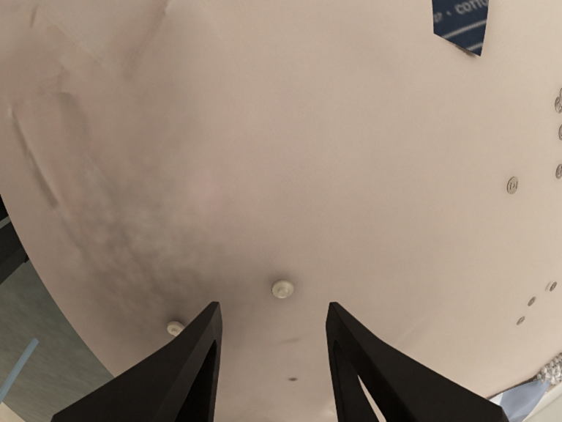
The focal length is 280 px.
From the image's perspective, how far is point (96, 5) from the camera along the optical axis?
0.091m

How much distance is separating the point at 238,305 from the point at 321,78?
138mm

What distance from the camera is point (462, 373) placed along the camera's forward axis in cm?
23.3

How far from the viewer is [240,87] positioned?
4.58 inches

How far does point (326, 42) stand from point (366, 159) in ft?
0.197

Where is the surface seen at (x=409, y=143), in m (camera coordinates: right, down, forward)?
(0.066, -0.035, 0.129)

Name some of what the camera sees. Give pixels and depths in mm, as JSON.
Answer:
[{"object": "off-white disc", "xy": [283, 285], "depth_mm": 154}]

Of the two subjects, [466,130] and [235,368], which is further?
[235,368]

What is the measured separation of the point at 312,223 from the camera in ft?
0.477

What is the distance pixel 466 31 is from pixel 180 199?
17.8cm

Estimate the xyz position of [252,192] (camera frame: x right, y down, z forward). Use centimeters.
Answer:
(-1.4, -0.9, 13.7)

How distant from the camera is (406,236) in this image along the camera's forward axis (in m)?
0.151

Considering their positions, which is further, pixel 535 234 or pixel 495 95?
pixel 535 234

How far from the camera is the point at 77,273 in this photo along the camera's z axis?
0.511 ft

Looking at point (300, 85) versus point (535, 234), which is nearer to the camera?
point (300, 85)

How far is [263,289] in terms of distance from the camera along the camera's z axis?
162 millimetres

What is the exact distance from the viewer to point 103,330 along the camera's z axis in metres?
0.179

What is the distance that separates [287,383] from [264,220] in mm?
159
